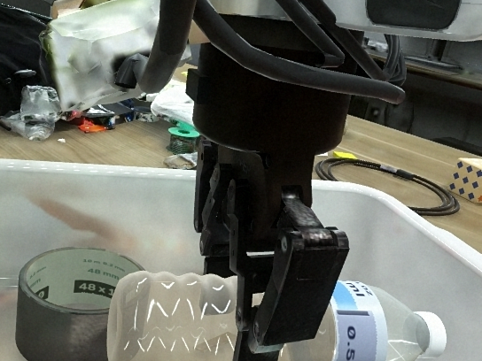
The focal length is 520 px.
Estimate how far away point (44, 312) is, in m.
0.310
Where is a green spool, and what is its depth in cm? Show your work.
Position in the image: (179, 135)
Edges: (170, 139), (195, 143)
Span in pixels = √((195 − 170)² + (143 − 139)²) = 25 px
Real span ≈ 3.9 cm
Distance from the camera = focal length × real span ÷ span in pixels = 520 × 3.9 ÷ 25 = 81.1 cm
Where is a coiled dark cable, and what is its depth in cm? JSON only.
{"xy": [379, 166], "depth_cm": 89.8}
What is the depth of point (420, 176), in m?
0.903
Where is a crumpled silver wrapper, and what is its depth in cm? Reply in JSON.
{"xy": [35, 119], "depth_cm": 76.1}
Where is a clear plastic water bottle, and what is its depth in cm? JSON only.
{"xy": [143, 340], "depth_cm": 25.0}
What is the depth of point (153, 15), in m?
0.143
